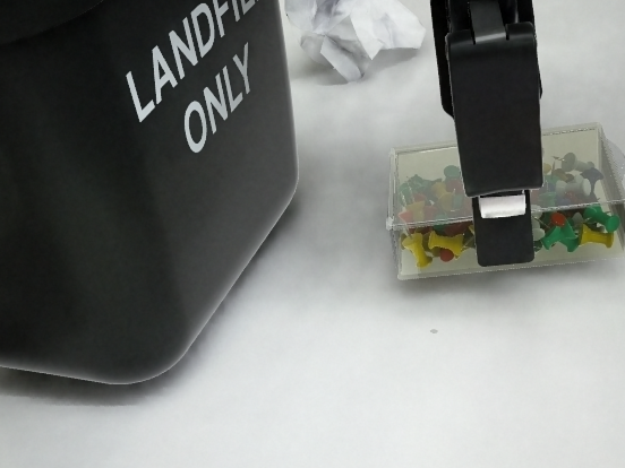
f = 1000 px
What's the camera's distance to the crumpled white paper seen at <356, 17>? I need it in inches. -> 22.6
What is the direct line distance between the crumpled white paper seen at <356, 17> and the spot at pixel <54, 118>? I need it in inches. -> 11.8
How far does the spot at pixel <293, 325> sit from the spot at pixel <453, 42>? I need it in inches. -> 5.7
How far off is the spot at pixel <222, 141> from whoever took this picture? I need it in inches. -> 15.3
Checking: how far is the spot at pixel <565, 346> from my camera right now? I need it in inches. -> 14.3
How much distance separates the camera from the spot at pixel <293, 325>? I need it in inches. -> 15.9
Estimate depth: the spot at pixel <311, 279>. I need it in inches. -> 16.9
